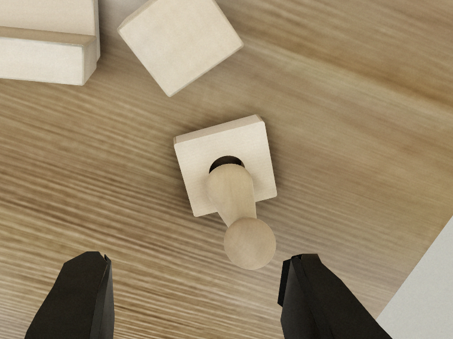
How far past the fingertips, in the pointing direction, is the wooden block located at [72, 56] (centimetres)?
6
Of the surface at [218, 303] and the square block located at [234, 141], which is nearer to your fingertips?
square block located at [234, 141]
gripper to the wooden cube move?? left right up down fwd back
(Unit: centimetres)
0 left, 7 up, 4 forward
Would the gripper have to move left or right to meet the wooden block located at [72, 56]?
left
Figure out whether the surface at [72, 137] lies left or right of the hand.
left
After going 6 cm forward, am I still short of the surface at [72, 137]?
Yes.
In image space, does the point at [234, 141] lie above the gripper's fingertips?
Yes.
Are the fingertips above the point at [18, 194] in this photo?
No.
